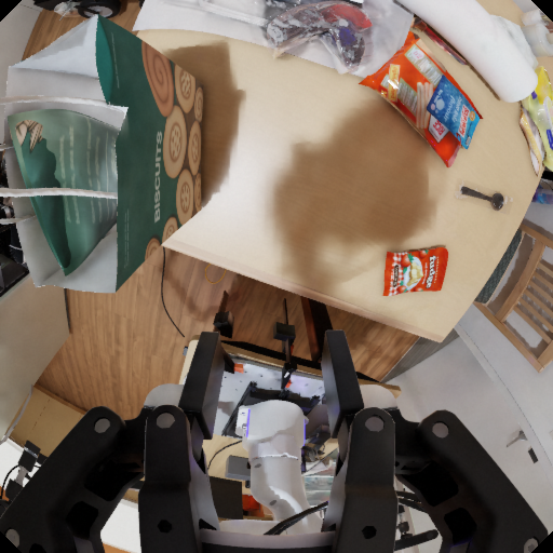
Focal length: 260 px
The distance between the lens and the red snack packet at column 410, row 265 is 450 mm.
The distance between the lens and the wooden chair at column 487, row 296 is 889 mm.
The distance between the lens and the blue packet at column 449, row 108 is 298 mm.
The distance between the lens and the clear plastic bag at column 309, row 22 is 225 mm.
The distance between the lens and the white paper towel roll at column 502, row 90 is 244 mm.
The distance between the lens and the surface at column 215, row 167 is 382 mm.
